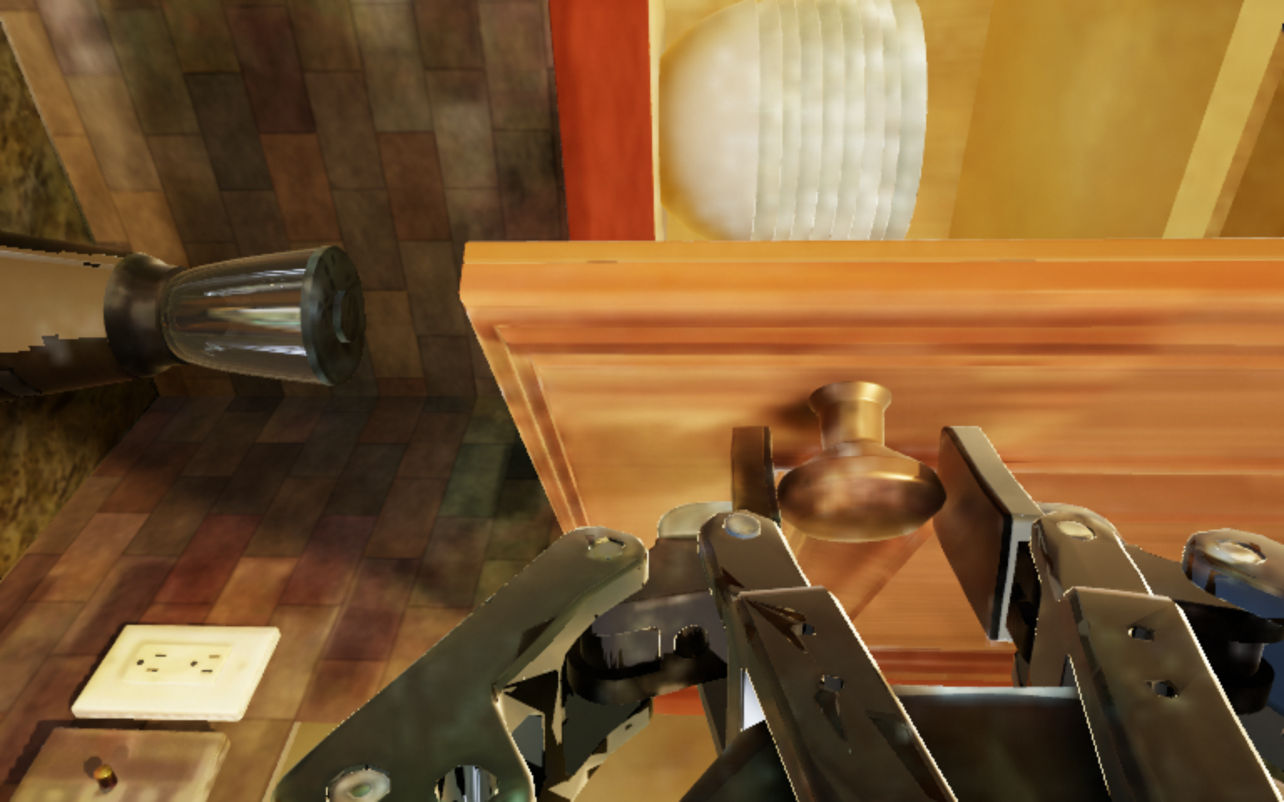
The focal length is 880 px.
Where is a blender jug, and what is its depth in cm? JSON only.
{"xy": [273, 309], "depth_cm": 63.3}
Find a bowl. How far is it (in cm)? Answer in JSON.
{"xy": [830, 116], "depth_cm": 49.0}
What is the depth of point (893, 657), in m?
0.473
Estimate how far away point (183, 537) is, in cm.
74.9
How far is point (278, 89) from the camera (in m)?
0.735
